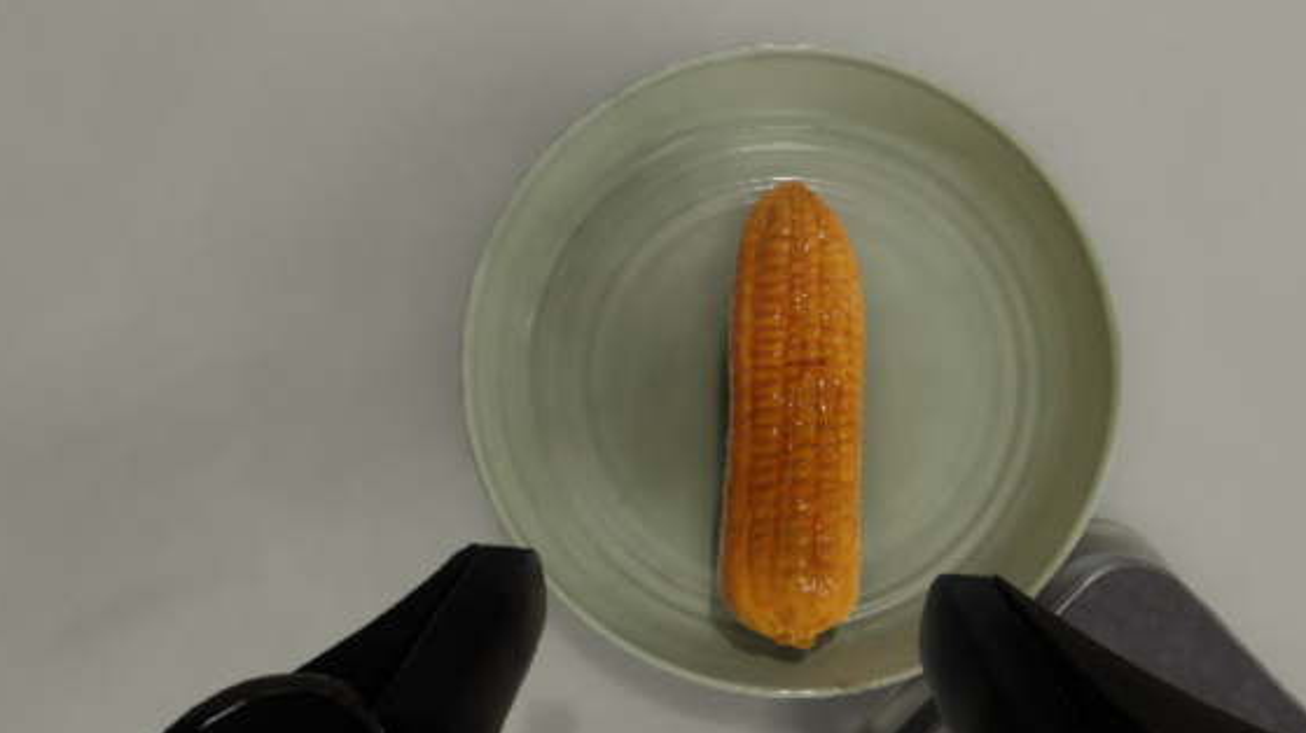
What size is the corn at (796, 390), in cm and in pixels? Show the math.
Actual span: about 12.9 cm
Edges: (785, 644), (806, 187)
Span in the image = sqrt((806 - 785)^2 + (644 - 187)^2) = 457 px
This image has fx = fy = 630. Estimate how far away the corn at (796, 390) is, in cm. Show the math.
Depth = focal length * actual span / span in the image = 630 * 12.9 / 457 = 17.8 cm
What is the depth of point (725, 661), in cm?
18.4
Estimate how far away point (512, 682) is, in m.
0.099
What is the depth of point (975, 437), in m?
0.207
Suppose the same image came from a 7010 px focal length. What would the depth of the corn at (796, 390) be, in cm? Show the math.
Depth = focal length * actual span / span in the image = 7010 * 12.9 / 457 = 197.9 cm
